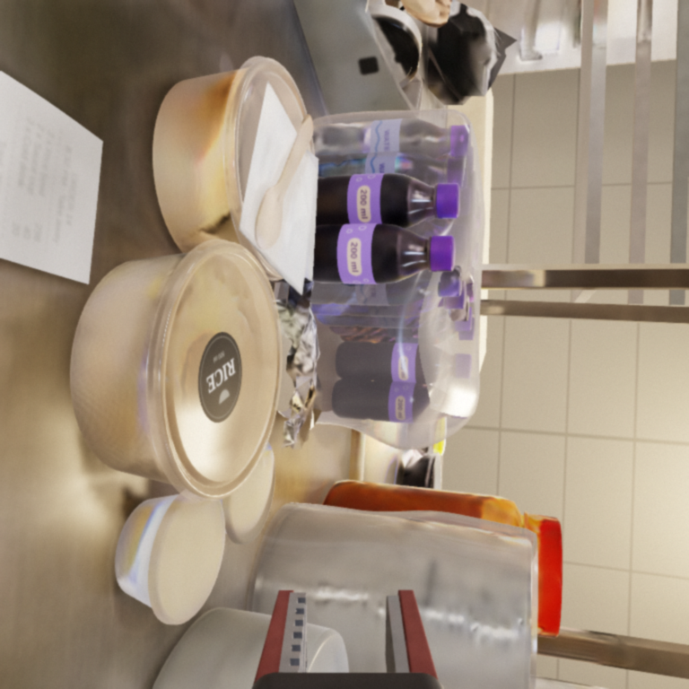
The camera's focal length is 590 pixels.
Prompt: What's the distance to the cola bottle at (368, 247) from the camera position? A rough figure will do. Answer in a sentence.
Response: Looking through the camera, the cola bottle at (368, 247) is about 47 centimetres away.

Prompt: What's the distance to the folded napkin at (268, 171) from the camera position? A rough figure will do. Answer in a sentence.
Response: Looking through the camera, the folded napkin at (268, 171) is about 37 centimetres away.

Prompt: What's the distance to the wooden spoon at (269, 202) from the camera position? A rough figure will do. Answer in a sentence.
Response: Looking through the camera, the wooden spoon at (269, 202) is about 37 centimetres away.

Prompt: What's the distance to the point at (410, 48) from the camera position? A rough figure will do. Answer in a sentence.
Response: Looking through the camera, the point at (410, 48) is about 60 centimetres away.

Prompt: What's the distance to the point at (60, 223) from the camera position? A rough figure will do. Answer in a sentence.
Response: Looking through the camera, the point at (60, 223) is about 28 centimetres away.

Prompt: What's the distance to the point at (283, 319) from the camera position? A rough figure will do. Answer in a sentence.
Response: Looking through the camera, the point at (283, 319) is about 44 centimetres away.

